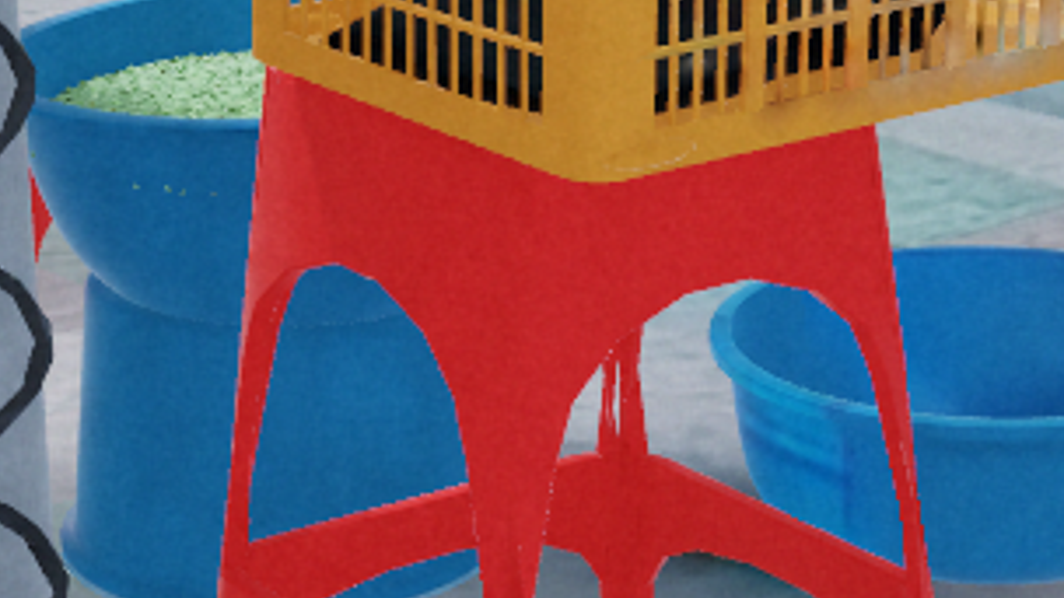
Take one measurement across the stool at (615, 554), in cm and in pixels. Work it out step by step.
Real size ≈ 41.7 cm
Edges: (224, 519), (930, 583)
Size in the image = √((930 − 224)² + (583 − 519)²) = 709 px
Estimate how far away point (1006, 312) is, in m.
2.582
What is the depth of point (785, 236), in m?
1.808
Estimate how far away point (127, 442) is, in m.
2.297
